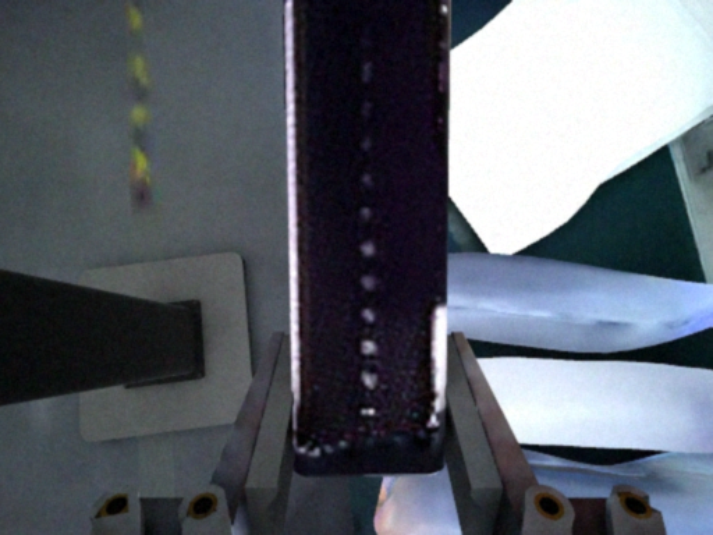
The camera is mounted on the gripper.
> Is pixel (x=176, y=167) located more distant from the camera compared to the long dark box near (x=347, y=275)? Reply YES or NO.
YES.
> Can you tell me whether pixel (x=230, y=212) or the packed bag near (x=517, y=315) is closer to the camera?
The packed bag near (x=517, y=315), I think.
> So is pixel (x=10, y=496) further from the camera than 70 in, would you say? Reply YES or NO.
NO.
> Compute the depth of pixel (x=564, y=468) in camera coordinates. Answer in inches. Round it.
That's 10 in.
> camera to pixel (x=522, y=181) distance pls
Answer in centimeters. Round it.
32 cm or so.
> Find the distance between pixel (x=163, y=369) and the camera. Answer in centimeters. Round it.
Roughly 85 cm.
